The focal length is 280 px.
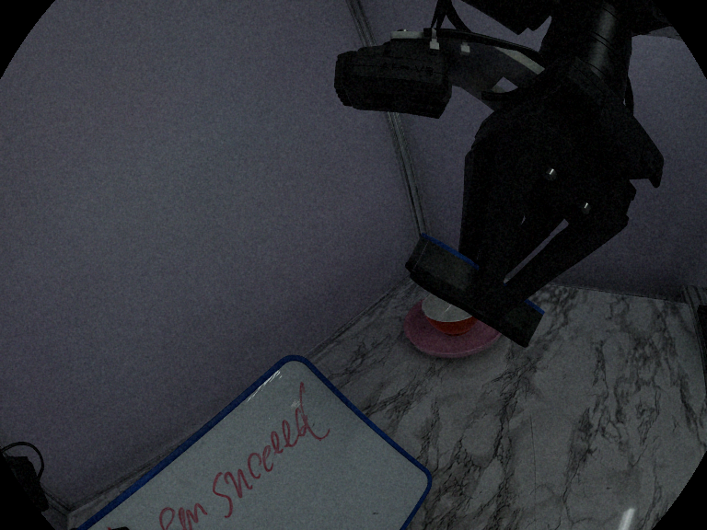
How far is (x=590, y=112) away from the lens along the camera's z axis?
6.7 cm

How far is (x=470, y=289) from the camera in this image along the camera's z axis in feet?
0.354

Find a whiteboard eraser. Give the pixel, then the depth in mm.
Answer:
(424,266), 106 mm

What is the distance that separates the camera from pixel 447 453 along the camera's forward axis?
0.893 ft

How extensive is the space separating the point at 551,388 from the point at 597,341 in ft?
0.437

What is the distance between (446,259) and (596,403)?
0.366 meters

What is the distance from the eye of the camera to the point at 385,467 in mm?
214

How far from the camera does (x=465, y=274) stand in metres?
0.104

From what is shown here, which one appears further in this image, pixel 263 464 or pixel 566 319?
pixel 566 319

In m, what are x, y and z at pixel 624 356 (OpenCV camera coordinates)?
(0.420, 0.142, 0.260)

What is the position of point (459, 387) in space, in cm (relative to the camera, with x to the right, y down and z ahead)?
(15.9, 18.4, 36.3)

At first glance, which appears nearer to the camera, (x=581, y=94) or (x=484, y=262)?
(x=581, y=94)

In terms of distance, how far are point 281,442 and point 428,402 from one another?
24.4cm

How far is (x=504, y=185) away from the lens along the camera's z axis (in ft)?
0.292

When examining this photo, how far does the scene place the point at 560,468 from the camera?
186 millimetres

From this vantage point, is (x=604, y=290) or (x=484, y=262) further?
(x=604, y=290)

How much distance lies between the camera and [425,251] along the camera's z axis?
109 mm

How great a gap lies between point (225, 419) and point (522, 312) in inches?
8.65
